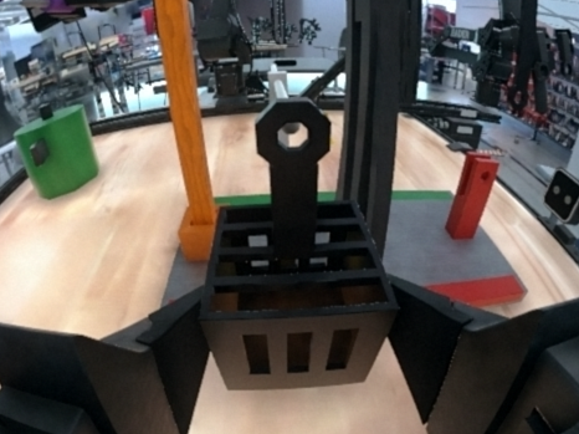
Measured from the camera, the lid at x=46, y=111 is 29 centimeters away.
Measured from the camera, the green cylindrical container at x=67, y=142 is 30 centimeters away.
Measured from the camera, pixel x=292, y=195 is 9 centimeters away.
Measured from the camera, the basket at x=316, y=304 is 14 centimeters away.
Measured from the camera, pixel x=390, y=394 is 13 centimeters away.
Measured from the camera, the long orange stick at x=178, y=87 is 15 centimeters away.
